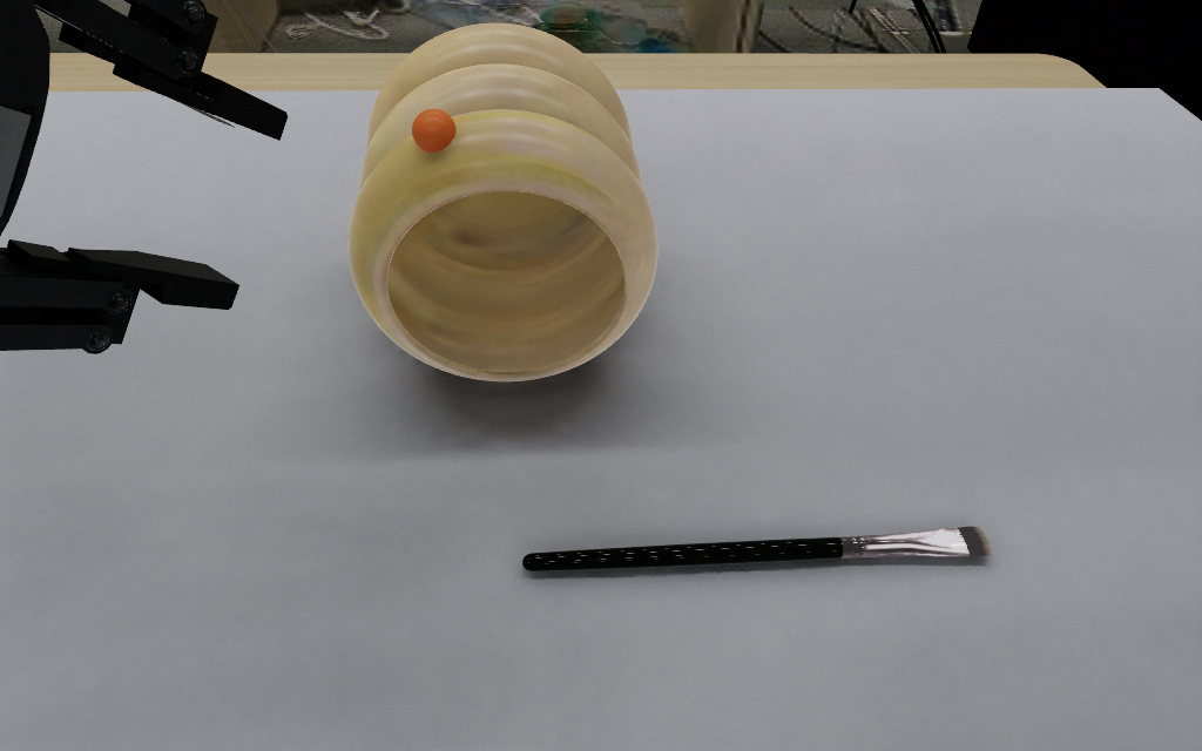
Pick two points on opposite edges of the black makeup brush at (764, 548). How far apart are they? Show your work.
Physical span: about 14.8 cm
Edge pixels: (523, 557), (988, 541)
Span in pixels = sqrt((988 - 523)^2 + (557 - 541)^2) = 465 px
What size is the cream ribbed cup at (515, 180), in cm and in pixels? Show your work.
Physical span: about 12.8 cm
Edge pixels: (477, 378), (545, 31)
Span in pixels = sqrt((545 - 477)^2 + (378 - 31)^2) = 354 px
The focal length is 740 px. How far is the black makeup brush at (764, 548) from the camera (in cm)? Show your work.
Depth = focal length * physical span / span in pixels = 740 * 14.8 / 465 = 23.6 cm
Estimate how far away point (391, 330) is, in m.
0.25
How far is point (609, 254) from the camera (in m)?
0.30
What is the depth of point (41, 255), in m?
0.16
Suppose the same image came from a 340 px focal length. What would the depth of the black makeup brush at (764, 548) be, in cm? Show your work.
Depth = focal length * physical span / span in pixels = 340 * 14.8 / 465 = 10.8 cm
